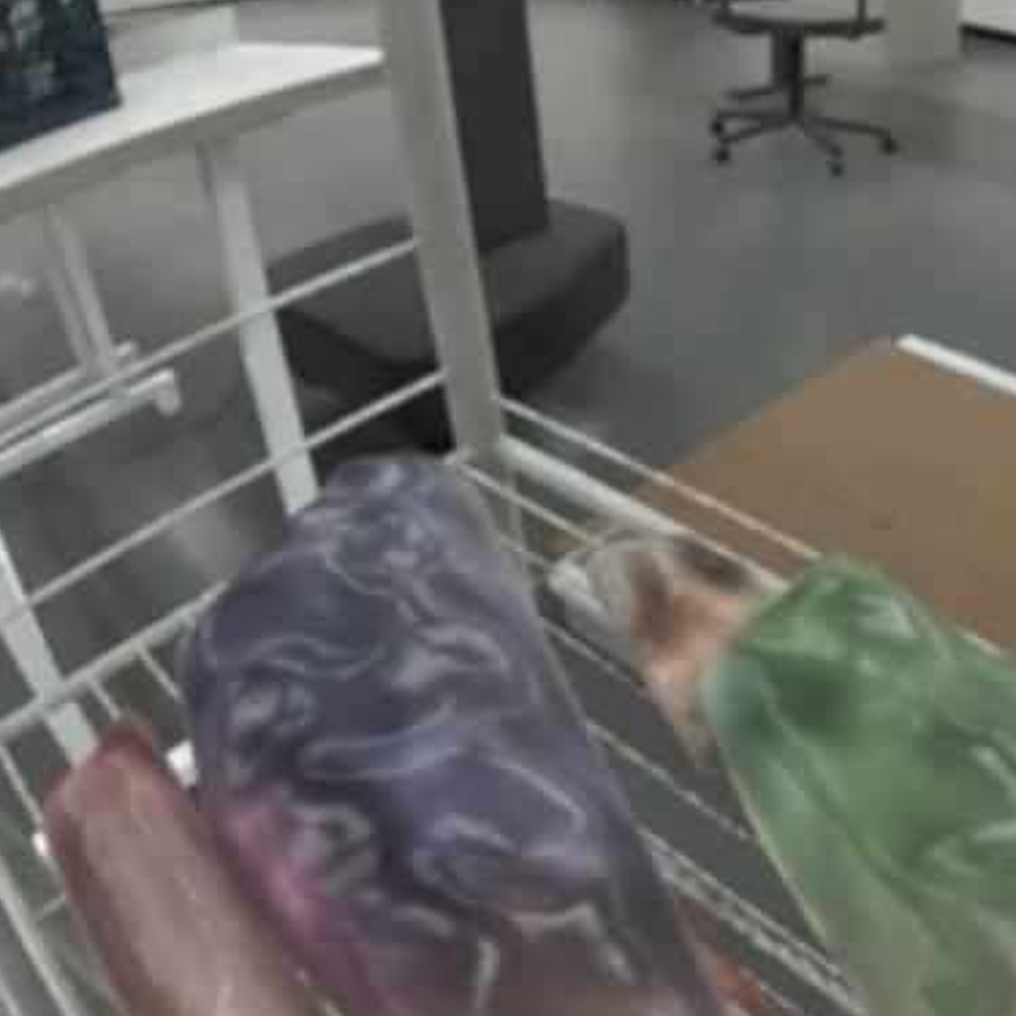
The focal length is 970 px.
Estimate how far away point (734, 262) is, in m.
2.169
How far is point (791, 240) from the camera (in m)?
2.265
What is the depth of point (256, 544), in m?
1.463
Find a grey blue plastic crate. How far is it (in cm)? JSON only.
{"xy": [69, 47], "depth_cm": 64.8}
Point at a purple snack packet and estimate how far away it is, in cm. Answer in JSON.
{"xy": [525, 916], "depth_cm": 17.6}
